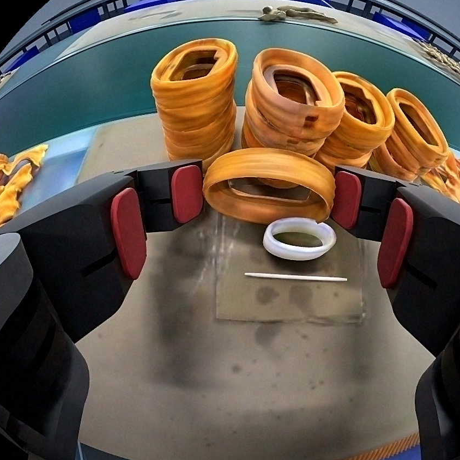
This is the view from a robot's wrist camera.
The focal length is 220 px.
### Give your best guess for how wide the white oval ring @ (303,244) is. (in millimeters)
about 33 millimeters

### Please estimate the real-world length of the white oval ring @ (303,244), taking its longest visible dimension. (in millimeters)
about 53 millimeters

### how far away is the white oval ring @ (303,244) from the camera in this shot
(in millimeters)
about 175 millimeters

